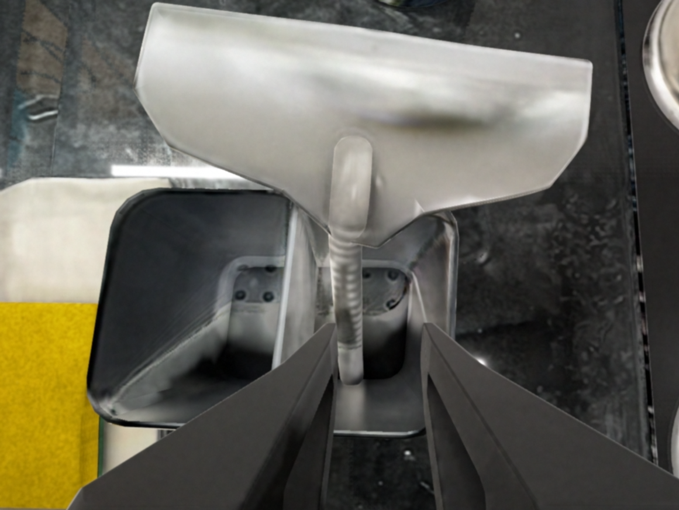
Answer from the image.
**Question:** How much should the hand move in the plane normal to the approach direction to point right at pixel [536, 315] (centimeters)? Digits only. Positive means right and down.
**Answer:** [+9.9, +7.5]

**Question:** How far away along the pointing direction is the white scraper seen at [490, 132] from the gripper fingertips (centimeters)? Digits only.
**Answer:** 5.1

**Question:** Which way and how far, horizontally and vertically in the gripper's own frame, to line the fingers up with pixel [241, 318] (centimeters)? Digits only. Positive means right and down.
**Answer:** [-8.0, +6.9]

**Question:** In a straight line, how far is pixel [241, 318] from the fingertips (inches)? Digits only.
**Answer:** 5.9

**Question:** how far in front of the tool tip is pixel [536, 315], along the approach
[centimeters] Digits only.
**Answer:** 11.9

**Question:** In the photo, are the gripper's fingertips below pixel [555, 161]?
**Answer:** yes

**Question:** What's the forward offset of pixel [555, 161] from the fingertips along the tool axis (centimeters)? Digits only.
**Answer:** 4.7

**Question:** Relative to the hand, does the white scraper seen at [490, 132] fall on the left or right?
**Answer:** right

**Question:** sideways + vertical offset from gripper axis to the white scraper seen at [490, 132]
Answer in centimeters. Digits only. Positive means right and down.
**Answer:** [+3.7, -4.7]

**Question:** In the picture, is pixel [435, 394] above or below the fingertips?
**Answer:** below

